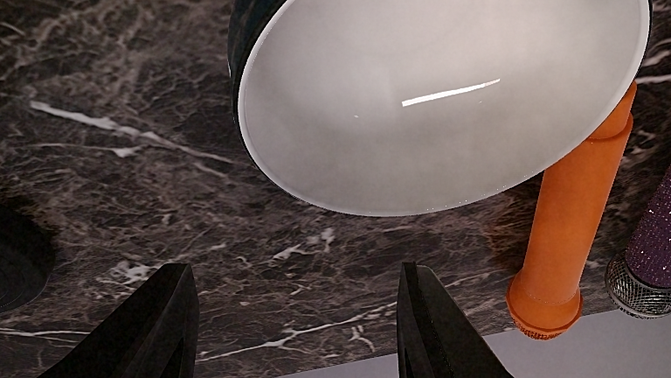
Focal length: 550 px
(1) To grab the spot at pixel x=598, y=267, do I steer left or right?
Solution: Right.
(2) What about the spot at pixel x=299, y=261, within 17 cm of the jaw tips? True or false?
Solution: False.
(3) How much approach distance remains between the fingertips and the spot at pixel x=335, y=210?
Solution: 2.7 in.
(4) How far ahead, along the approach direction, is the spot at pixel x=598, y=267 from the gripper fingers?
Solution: 8.6 in.
